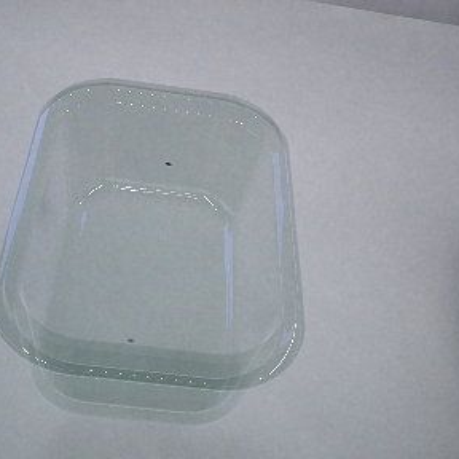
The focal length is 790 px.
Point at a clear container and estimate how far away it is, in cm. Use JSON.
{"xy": [104, 236], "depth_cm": 32.3}
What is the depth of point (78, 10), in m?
0.452
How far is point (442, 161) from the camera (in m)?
0.402
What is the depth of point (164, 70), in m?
0.422
